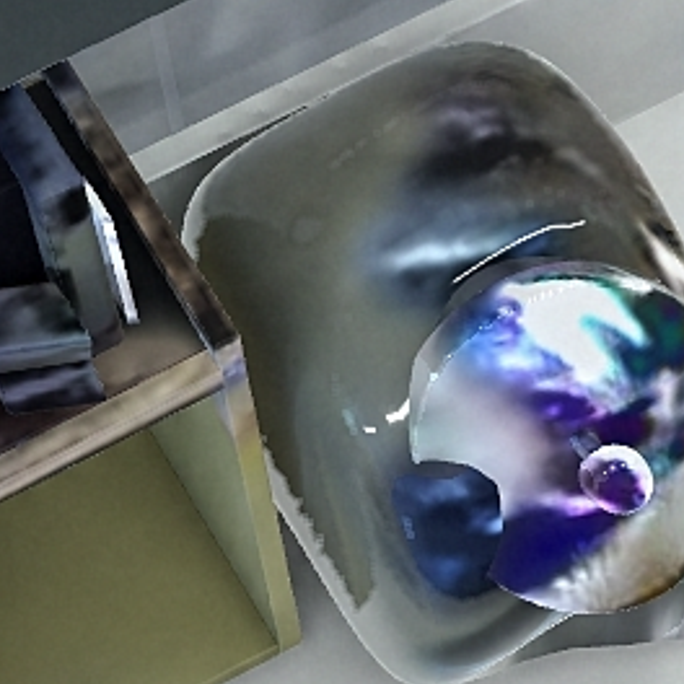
Work out how far the point at (115, 550) is from the camera's viewpoint.
=> Looks like 1.36 m.
Work out how far the point at (617, 677) is from the camera's viewpoint.
=> It's about 1.32 m away.
Camera-to-point at (283, 84) range?
=> It's about 1.34 m away.
